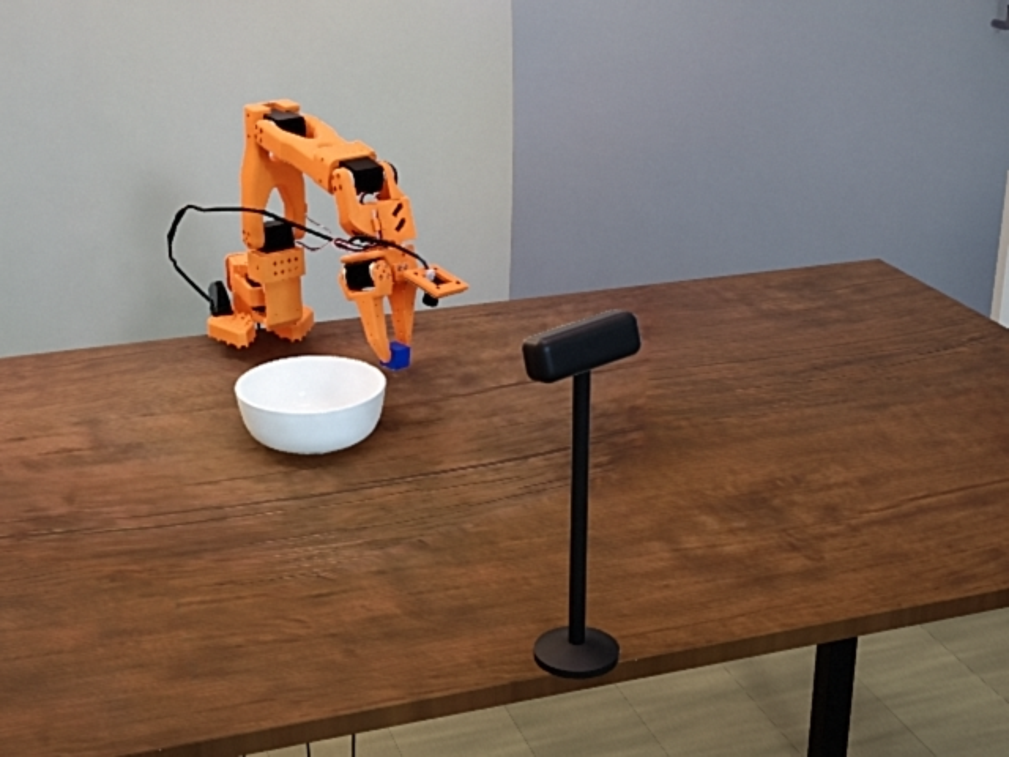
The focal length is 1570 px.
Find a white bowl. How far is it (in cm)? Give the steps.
Pixel: (303, 409)
Edge pixels: (238, 405), (383, 405)
Size in the image = 383 − 238 = 145 px
Actual size ≈ 12.8 cm
Depth = focal length × actual size ÷ size in the image = 1570 × 12.8 ÷ 145 = 138.6 cm
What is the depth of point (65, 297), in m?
2.165
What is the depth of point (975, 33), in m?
2.490
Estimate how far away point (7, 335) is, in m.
2.157
